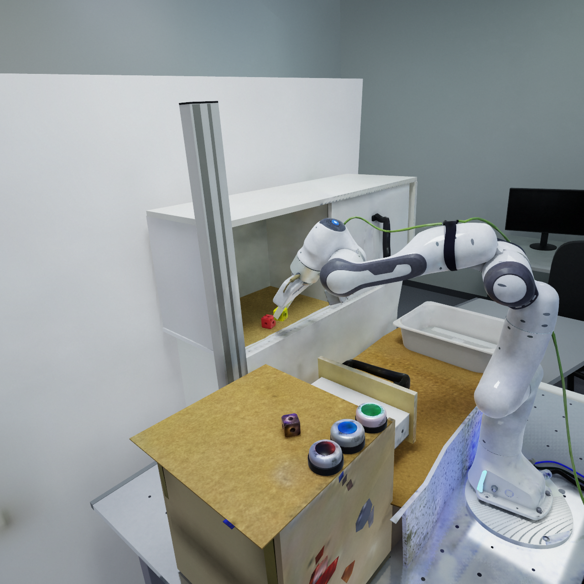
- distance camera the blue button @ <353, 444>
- ~909 mm
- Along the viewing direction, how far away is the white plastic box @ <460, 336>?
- ~1851 mm
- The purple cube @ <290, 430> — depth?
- ~975 mm
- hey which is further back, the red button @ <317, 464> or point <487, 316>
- point <487, 316>
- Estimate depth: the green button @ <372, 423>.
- ~963 mm
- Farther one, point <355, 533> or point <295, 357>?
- point <295, 357>
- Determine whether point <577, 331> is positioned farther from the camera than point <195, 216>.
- yes
